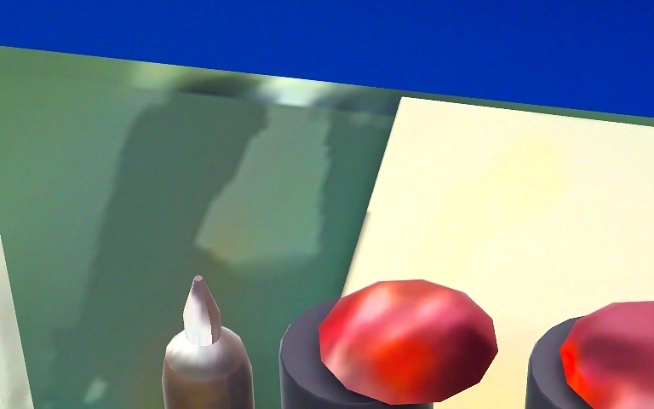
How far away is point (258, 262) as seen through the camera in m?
1.004

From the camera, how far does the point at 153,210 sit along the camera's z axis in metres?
1.044

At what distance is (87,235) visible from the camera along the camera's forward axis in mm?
1026

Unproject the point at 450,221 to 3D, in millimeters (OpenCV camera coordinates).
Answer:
(74, 10, 1006)

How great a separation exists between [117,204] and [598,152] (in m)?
0.303

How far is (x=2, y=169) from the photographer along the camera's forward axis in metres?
1.078

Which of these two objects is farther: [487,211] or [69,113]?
[69,113]

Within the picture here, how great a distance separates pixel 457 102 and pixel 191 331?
14.36 inches

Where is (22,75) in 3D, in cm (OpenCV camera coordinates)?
(-21.0, -8.9, 115.8)

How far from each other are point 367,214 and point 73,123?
226mm

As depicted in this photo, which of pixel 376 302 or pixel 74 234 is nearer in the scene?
pixel 376 302

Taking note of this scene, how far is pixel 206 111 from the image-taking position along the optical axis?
44.18 inches

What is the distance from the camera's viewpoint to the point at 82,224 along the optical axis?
1.035 metres

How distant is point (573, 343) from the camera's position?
76.7 cm

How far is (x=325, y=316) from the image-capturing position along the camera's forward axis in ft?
2.629

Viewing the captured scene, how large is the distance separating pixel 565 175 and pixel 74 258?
1.001 ft

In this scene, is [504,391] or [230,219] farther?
[230,219]
